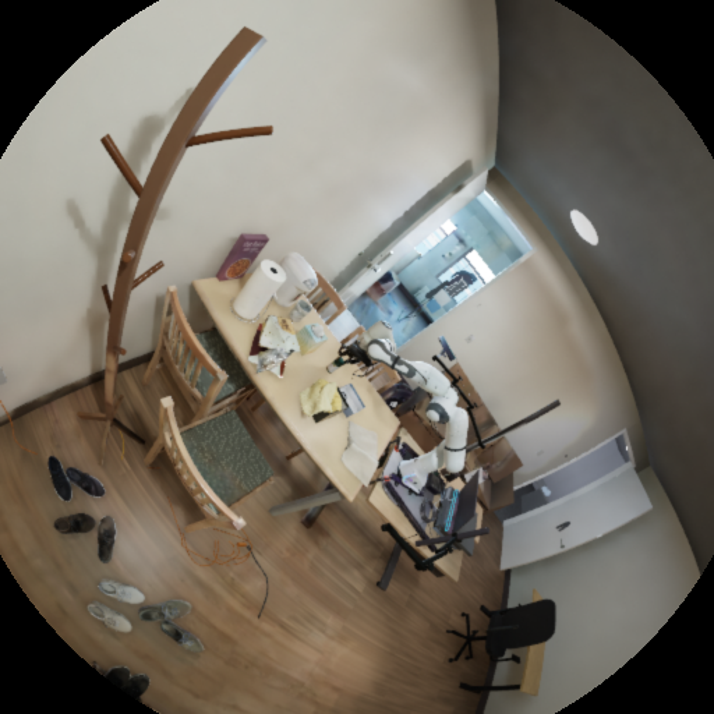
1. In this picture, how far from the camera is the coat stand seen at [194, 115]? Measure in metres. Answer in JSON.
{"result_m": 0.29}
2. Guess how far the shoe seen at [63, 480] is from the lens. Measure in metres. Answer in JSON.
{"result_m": 0.72}
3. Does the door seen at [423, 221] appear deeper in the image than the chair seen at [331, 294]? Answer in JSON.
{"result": true}
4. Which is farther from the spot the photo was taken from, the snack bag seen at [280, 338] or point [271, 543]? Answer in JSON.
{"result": "point [271, 543]"}
